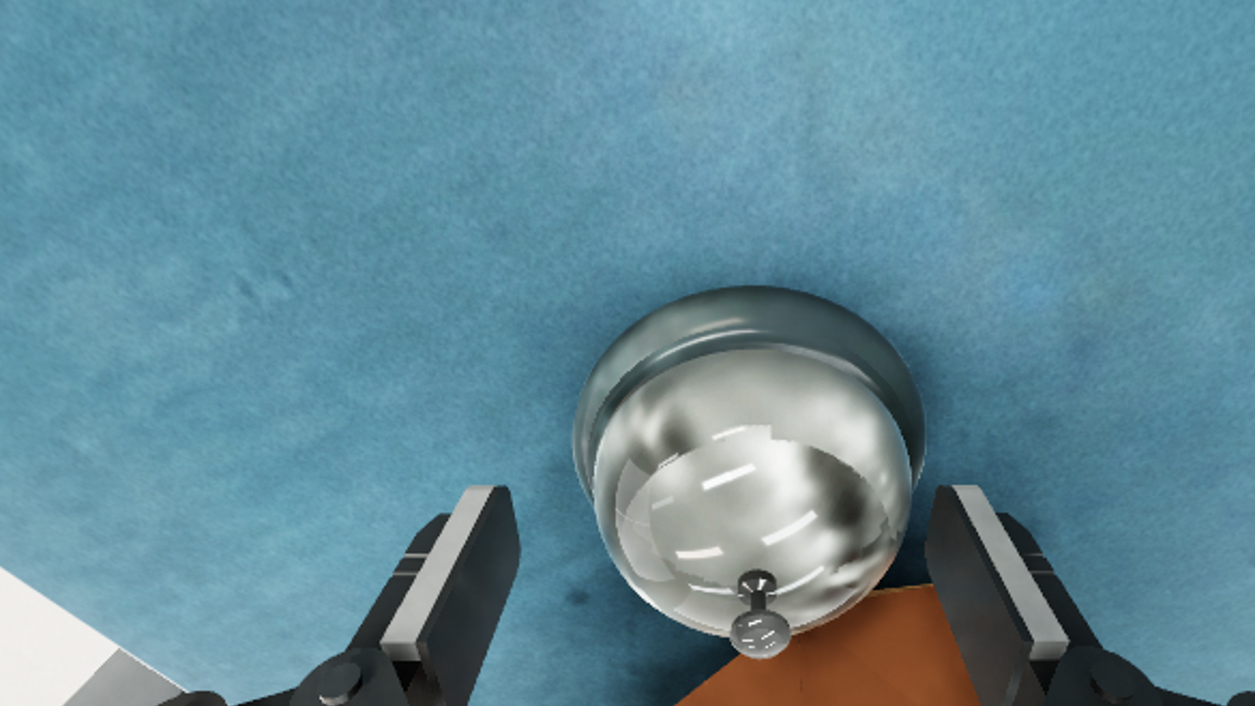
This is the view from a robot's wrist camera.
**Would you say the silver dome call bell at [694, 445] is wider than 4 cm?**
yes

**The silver dome call bell at [694, 445] — depth? Answer in a sentence.**
Its depth is about 10.5 cm.

